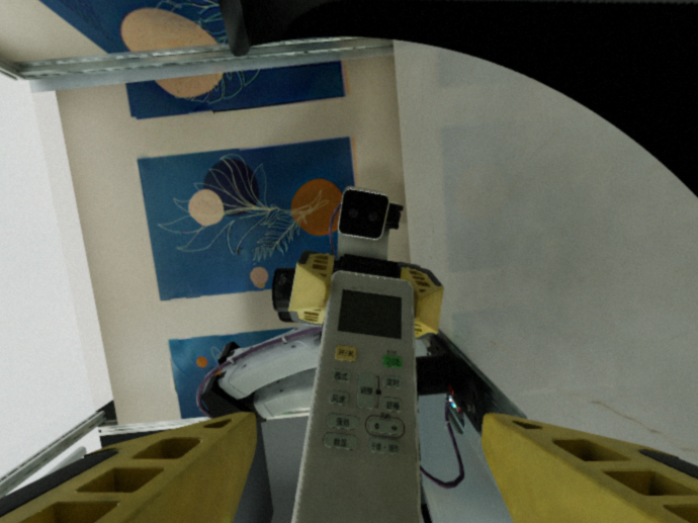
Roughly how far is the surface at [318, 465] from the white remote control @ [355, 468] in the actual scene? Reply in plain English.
About 1.7 centimetres.
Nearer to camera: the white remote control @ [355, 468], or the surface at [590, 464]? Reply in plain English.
The surface at [590, 464], it seems.
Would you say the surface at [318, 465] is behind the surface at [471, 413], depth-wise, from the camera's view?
no
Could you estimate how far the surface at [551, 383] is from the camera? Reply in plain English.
21.6 centimetres from the camera.
